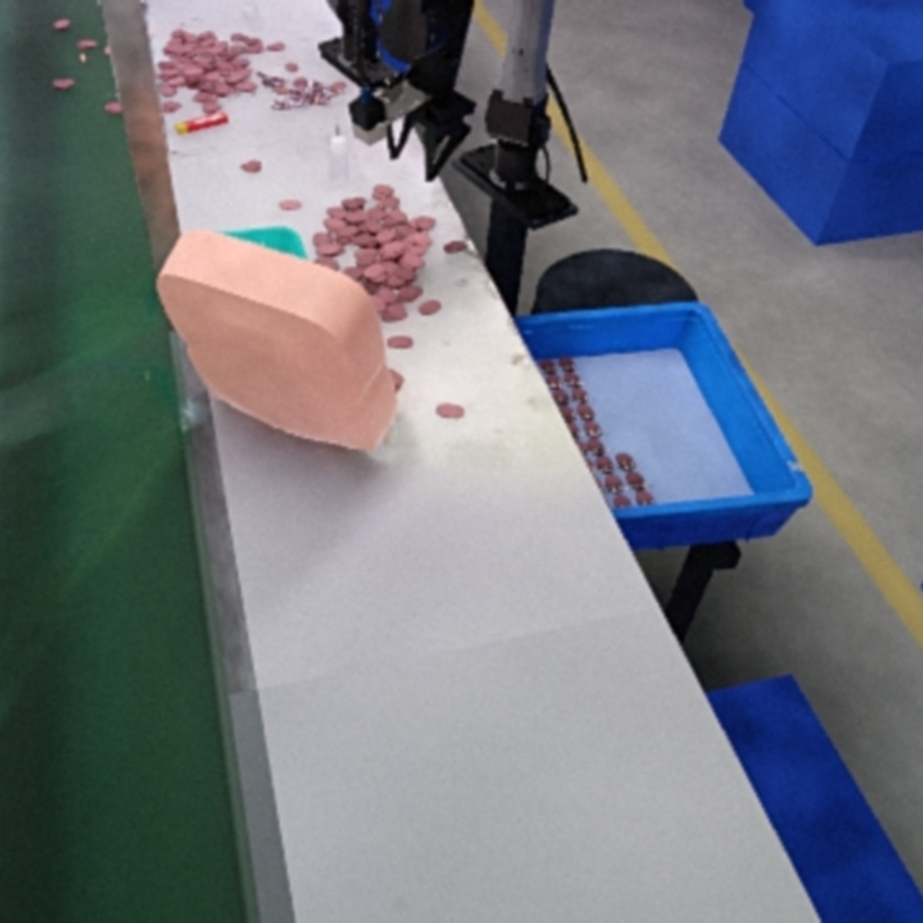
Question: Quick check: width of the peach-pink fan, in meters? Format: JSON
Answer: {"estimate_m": 0.26}

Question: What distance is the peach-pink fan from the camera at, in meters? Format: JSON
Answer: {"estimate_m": 0.93}

